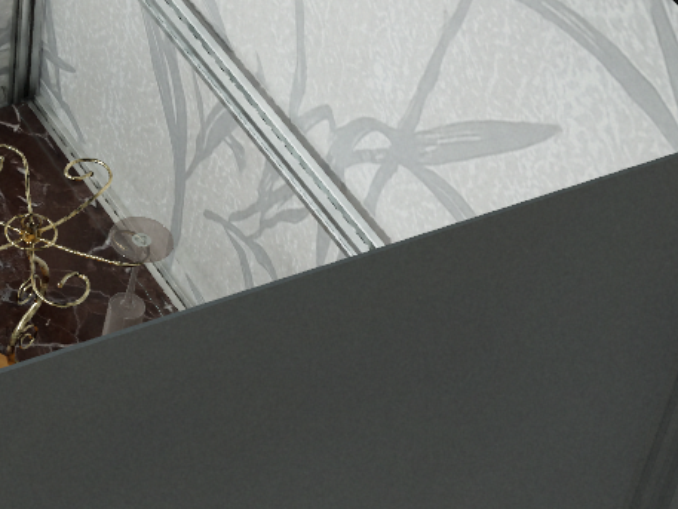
Input: Depth estimate for the clear wine glass at <128, 233>, please.
a: 2.39m b: 3.47m
Output: a: 2.39m
Input: Depth estimate for the spot at pixel <11, 204>, please.
a: 2.89m b: 4.64m
Output: a: 2.89m
Input: Depth estimate for the spot at pixel <203, 60>, please.
a: 2.53m b: 1.02m c: 1.61m
Output: a: 2.53m
